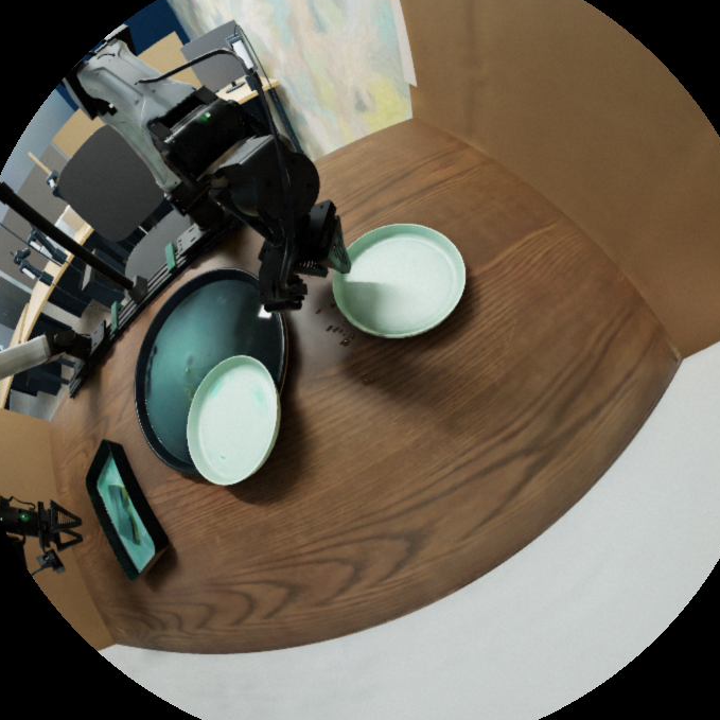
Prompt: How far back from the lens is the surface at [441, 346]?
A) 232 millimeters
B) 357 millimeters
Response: B

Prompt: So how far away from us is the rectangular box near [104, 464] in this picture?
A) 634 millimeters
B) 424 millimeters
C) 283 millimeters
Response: B

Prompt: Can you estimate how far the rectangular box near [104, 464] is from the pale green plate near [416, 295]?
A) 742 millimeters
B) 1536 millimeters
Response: A

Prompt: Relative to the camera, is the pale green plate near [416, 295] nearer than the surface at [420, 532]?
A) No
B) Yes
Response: A

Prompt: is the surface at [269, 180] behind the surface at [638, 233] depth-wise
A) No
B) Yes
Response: A

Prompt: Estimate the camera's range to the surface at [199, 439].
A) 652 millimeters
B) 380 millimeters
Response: B

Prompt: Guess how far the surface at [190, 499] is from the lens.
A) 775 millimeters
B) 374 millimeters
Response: B

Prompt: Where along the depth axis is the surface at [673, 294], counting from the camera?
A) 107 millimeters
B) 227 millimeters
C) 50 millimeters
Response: B

